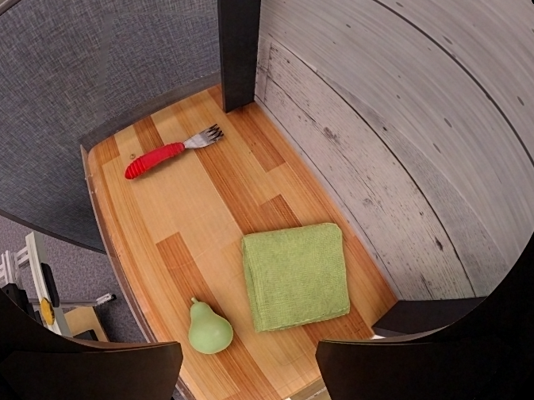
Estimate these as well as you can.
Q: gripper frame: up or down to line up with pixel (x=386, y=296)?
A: down
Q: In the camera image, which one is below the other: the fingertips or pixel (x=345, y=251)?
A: the fingertips
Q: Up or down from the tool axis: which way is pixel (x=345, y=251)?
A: down
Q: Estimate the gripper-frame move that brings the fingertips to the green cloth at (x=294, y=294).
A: right 4.9 centimeters, down 5.0 centimeters, forward 12.0 centimeters
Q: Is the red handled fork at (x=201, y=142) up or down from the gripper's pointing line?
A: up
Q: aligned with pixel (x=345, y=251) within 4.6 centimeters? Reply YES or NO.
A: NO
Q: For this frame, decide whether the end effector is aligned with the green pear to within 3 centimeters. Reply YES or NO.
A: NO
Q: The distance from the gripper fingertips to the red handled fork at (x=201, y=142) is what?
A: 24.9 centimeters
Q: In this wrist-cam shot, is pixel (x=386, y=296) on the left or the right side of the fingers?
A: right
